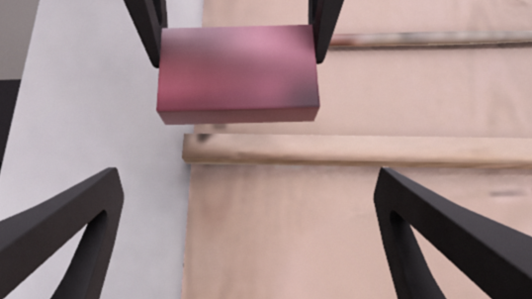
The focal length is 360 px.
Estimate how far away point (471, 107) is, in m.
0.28
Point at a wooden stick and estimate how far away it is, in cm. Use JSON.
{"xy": [463, 36], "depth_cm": 28.5}
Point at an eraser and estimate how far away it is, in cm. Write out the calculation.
Location: (285, 83)
Edge pixels: (158, 76), (317, 72)
Apparent size = sqrt((317 - 158)^2 + (76 - 72)^2) = 159 px
Actual size: about 5.7 cm
Depth = focal length * actual size / apparent size = 360 * 5.7 / 159 = 12.9 cm
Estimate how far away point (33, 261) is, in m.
0.08
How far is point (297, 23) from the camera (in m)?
0.30
